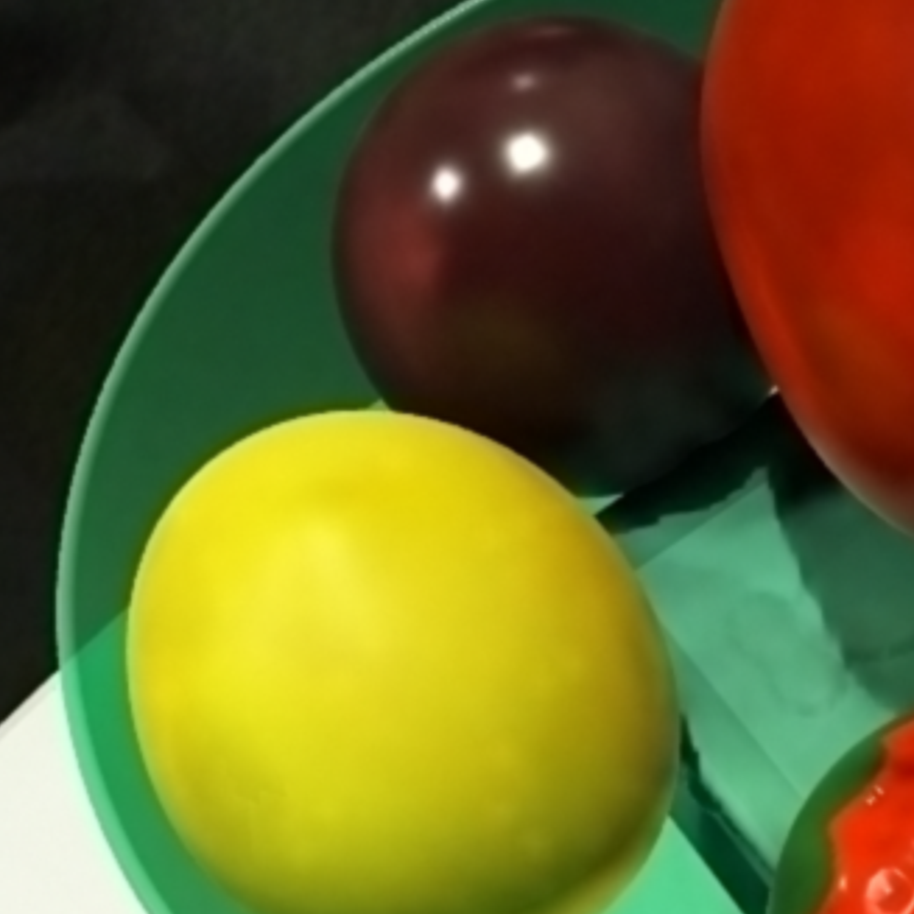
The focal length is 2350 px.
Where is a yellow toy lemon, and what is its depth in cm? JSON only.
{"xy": [401, 596], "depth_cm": 20.8}
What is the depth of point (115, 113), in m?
1.486
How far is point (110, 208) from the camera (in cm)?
144.6
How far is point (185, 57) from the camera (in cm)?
149.3
